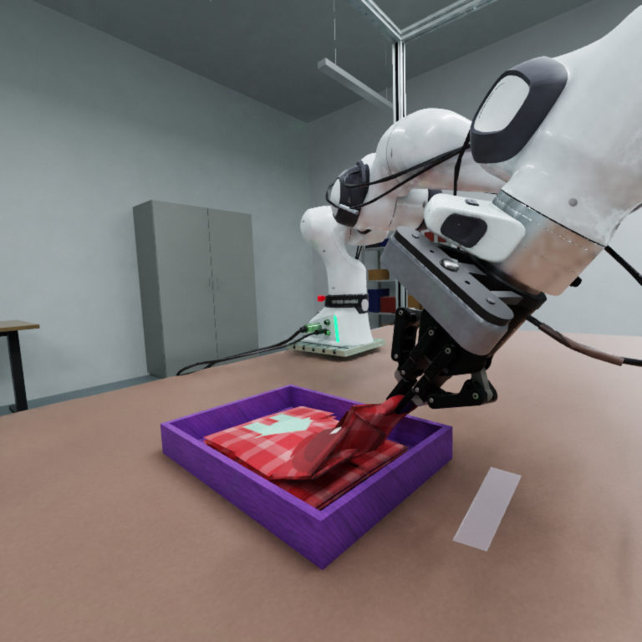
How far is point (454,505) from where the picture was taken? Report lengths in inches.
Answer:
13.2
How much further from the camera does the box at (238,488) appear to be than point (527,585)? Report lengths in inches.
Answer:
3.6
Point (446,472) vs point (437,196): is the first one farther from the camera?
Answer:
Yes.
